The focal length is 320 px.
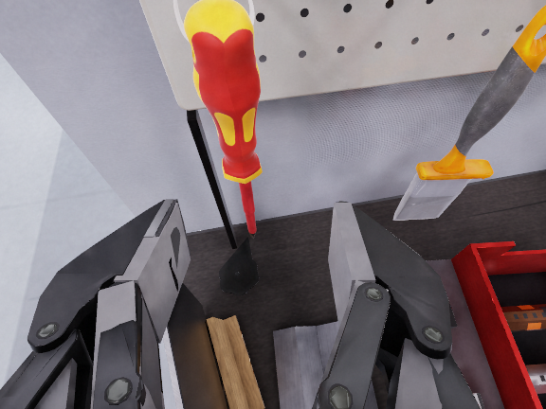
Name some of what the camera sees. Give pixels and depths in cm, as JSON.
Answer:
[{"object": "red screwdriver", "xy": [224, 87], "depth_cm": 13.4}, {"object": "orange putty knife", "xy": [431, 203], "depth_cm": 30.2}]

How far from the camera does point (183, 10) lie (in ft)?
0.628

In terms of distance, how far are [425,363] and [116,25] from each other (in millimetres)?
270

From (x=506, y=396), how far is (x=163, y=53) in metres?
0.385

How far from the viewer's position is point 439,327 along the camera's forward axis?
0.223ft

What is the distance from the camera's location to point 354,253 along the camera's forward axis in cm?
8.7

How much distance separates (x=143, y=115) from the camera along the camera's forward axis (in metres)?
0.298

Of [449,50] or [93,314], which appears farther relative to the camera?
[449,50]

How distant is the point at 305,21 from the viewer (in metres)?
0.208

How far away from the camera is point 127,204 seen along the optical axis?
1.335ft

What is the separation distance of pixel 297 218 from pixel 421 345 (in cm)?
43.1

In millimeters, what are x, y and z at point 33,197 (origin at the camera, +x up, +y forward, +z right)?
(34, 1578, -1159)

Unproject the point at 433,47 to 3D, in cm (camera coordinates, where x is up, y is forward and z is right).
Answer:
(12.2, 24.1, 12.6)

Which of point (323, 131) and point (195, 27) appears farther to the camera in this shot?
point (323, 131)

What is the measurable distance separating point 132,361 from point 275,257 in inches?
15.94

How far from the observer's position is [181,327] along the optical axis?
10.47 inches

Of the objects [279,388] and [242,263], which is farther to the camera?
[242,263]

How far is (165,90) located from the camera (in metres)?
0.279
